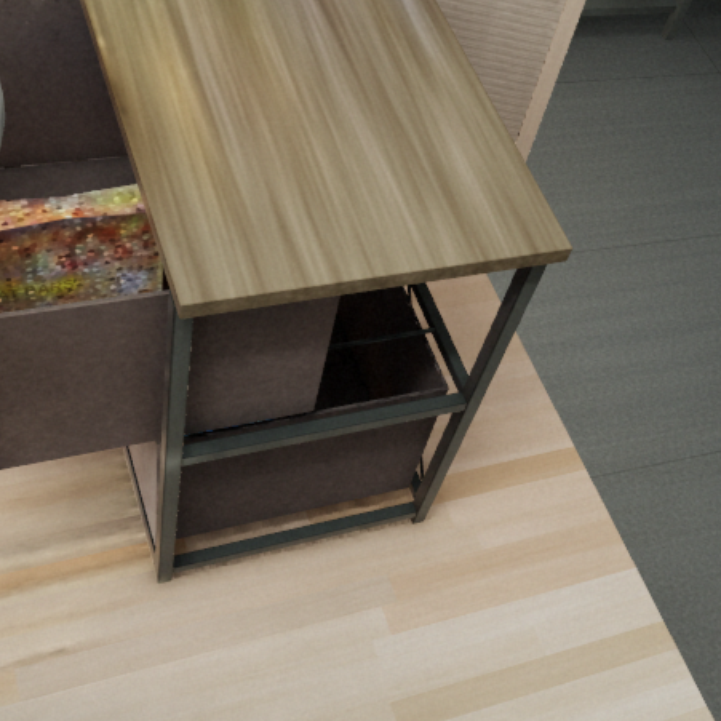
**How far off is the drawer cabinet near [346, 111] from whoever took this picture? (Unit: m)**
0.876

**Determine whether the spot at [245, 216] is positioned farther from the camera than the spot at [347, 419]. True or false?**
False.

**How much distance lies between the spot at [347, 419] and the drawer cabinet near [346, 111], point to point? (Unit: m)**
0.271

**What's the distance to the spot at [104, 155] from the camera position? (Unit: m)**
1.100

**Is the spot at [143, 341] more distant from the camera than 0.3 m? True or false?**
True.

**What's the depth of the spot at [528, 226] in this frame? (Unit: m)**
0.836

**Quick one: depth of the spot at [277, 163]? (Unit: m)**
0.827

**I'd like the distance from the camera to the spot at [317, 195]. (Unit: m)**
0.815

